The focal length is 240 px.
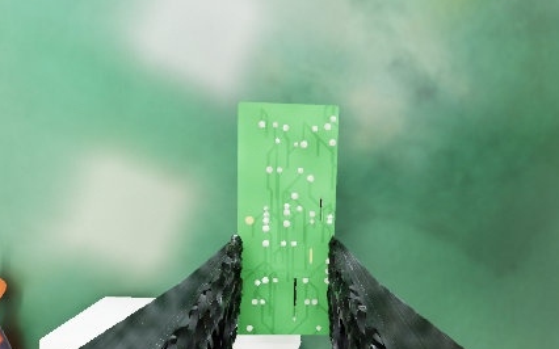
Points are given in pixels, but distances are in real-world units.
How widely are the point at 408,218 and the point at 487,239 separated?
0.194 feet

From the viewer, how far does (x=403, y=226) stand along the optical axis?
0.512 ft

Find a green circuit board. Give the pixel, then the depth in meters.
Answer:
(297, 133), 0.088 meters

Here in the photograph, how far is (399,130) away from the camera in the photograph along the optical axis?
156 millimetres

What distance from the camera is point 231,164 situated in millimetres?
163

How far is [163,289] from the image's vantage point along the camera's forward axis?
0.17 metres

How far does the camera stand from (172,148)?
6.52 inches

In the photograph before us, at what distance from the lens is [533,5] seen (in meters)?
0.15

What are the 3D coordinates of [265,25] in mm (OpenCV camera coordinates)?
(-6, -93, 161)

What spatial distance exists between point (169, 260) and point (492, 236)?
222 millimetres

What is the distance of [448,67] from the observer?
15.3cm

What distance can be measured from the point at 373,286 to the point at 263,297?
0.05 meters

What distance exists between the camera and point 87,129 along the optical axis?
16.9 cm

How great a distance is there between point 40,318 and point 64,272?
0.115 feet

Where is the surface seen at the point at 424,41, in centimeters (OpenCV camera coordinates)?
(9.7, -8.6, 15.4)

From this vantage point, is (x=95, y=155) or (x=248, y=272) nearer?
(x=248, y=272)
